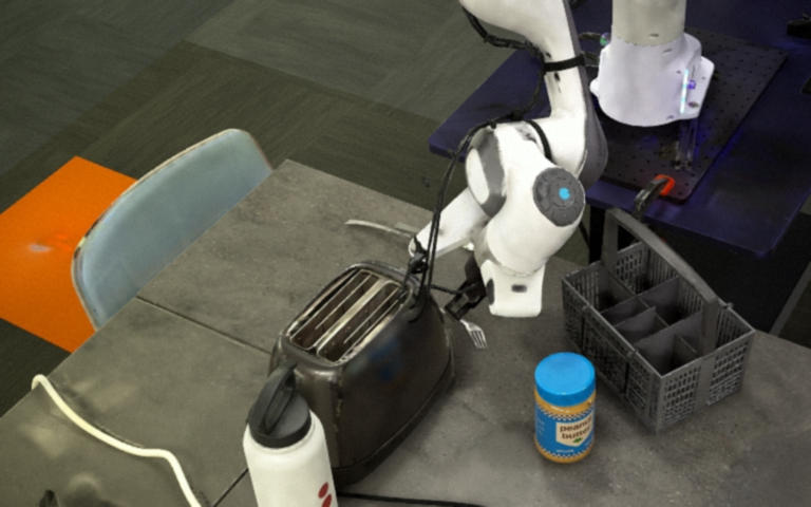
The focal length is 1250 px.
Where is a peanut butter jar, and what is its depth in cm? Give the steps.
Pixel: (555, 437)
Edges: (535, 424), (594, 425)
Size in pixels = √((594 - 535)² + (425 - 424)²) = 59 px
True size ≈ 7.3 cm
Depth = focal length × true size / size in pixels = 1250 × 7.3 / 59 = 154.7 cm
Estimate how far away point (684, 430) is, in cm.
160.1
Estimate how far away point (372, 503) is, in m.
1.553
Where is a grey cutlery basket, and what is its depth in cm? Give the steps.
Pixel: (635, 330)
Edges: (592, 263), (722, 400)
Size in pixels = √((722 - 592)² + (400 - 263)²) = 189 px
True size ≈ 24.6 cm
Depth = focal length × true size / size in pixels = 1250 × 24.6 / 189 = 162.7 cm
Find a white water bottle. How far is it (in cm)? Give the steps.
Pixel: (283, 470)
Edges: (250, 473), (328, 457)
Size in pixels = √((328 - 250)² + (473 - 457)²) = 80 px
True size ≈ 8.8 cm
Depth = focal length × true size / size in pixels = 1250 × 8.8 / 80 = 137.5 cm
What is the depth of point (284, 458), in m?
1.354
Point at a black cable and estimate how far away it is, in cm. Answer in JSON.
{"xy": [396, 500], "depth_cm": 154.3}
